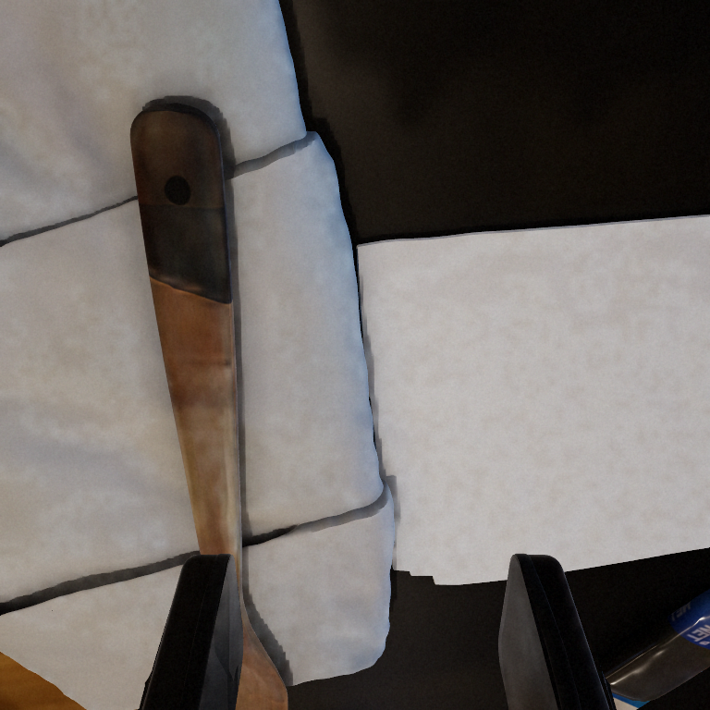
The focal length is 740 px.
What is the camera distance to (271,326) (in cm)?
22.7

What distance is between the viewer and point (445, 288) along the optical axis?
23.8 centimetres

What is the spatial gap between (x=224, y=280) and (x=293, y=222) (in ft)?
0.083

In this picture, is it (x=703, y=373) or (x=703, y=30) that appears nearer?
(x=703, y=30)

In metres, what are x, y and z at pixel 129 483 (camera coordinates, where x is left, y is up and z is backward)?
(0.081, -0.047, -0.268)

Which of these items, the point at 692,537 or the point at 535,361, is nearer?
the point at 535,361

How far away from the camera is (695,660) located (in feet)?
1.181

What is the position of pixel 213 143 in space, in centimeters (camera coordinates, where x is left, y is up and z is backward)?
(3.5, 5.3, -18.5)

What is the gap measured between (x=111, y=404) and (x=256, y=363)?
0.170 feet

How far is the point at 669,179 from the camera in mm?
221

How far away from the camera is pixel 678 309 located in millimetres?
246

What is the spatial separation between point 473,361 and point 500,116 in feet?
0.279

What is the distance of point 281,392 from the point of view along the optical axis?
242 millimetres

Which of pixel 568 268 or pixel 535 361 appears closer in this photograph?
pixel 568 268

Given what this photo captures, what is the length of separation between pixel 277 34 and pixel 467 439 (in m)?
0.160

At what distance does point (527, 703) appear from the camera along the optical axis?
0.318 feet

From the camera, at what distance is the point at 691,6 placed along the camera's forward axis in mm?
191
